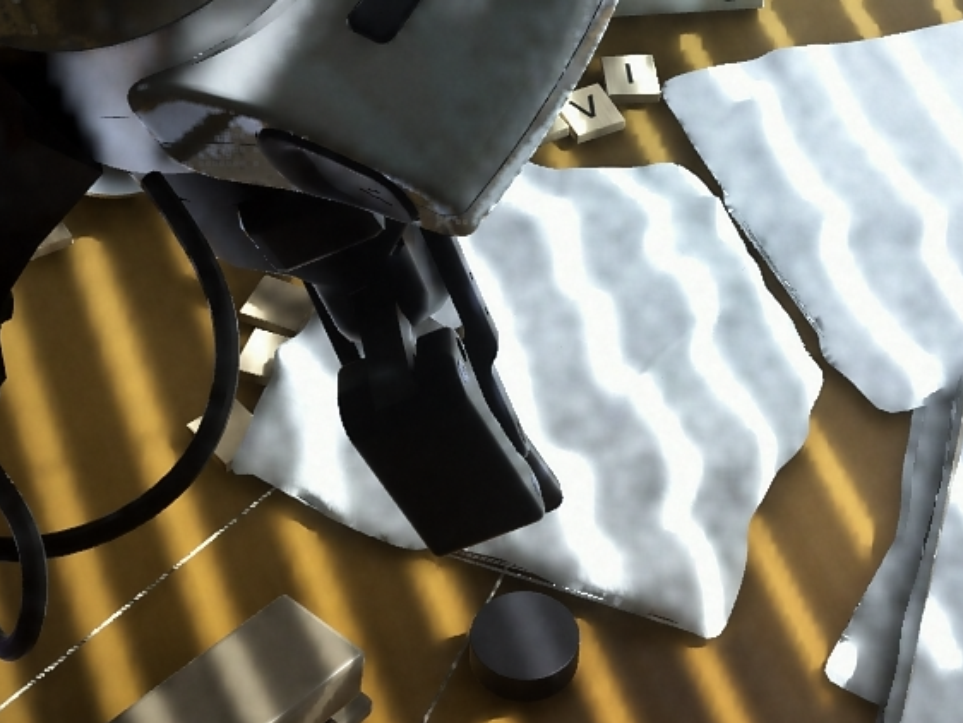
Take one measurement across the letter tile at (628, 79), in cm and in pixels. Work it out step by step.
Actual size ≈ 1.9 cm
Edge pixels: (603, 80), (657, 78)
Size in the image = √((657 - 603)² + (80 - 78)²) = 54 px
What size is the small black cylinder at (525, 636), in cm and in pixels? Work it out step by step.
Actual size ≈ 3.2 cm
Edge pixels: (525, 591), (525, 702)
Size in the image = 702 - 591 = 111 px
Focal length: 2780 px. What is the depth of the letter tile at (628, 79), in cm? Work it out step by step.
Depth = focal length × actual size / size in the image = 2780 × 1.9 / 54 = 97.8 cm
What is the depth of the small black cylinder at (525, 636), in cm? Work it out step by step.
Depth = focal length × actual size / size in the image = 2780 × 3.2 / 111 = 80.1 cm
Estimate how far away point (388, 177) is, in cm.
50.3
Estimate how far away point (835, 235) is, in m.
0.896
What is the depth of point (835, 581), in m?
0.808
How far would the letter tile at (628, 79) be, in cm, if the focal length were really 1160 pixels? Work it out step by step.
Depth = focal length × actual size / size in the image = 1160 × 1.9 / 54 = 40.8 cm
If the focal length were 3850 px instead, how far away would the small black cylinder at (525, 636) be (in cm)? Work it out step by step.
Depth = focal length × actual size / size in the image = 3850 × 3.2 / 111 = 111.0 cm
